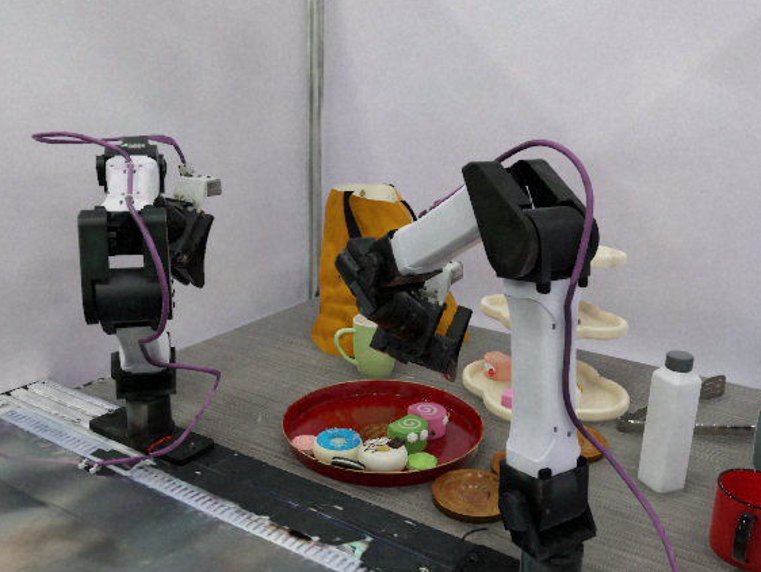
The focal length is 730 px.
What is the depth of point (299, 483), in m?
0.970
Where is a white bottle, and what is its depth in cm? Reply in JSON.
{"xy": [670, 405], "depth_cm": 93.6}
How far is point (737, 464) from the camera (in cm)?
105.6
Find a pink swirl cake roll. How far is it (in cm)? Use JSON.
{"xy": [438, 420], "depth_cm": 108.6}
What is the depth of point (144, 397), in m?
1.031
